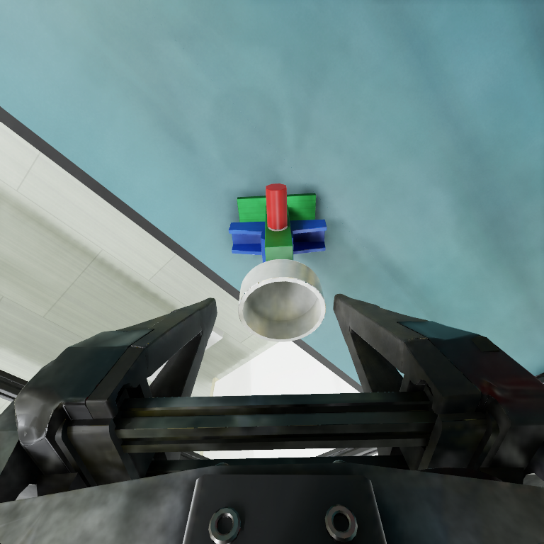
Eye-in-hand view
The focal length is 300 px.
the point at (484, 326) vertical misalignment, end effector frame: down 4 inches
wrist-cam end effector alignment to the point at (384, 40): right 3 inches, up 5 inches
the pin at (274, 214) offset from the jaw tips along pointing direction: 2 inches
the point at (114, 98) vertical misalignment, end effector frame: up 4 inches
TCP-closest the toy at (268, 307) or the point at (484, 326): the toy at (268, 307)
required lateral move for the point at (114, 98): left
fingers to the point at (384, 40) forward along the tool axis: 3 inches
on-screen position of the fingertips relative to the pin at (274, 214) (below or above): below
